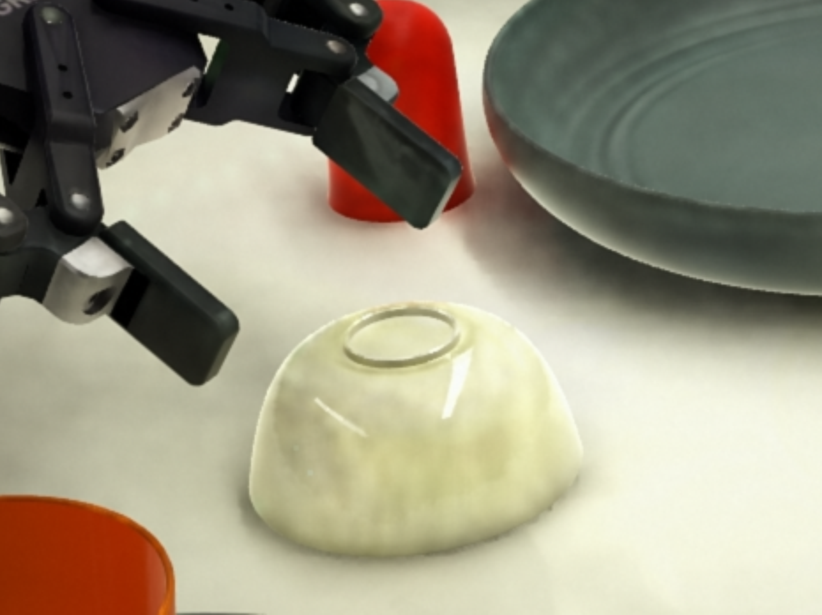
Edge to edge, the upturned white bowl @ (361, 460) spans 3in.
